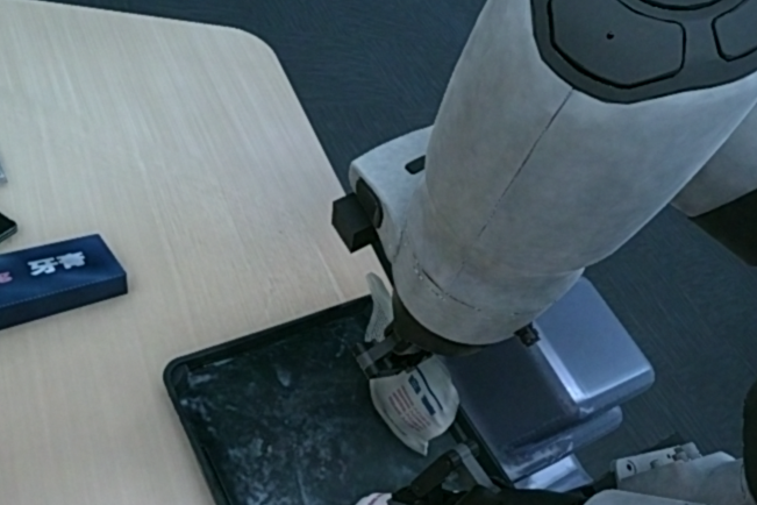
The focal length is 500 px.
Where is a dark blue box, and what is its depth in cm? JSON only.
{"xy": [57, 271], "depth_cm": 45.3}
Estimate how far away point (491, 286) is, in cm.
21.2
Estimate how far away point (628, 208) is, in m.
0.15
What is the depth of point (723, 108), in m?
0.12
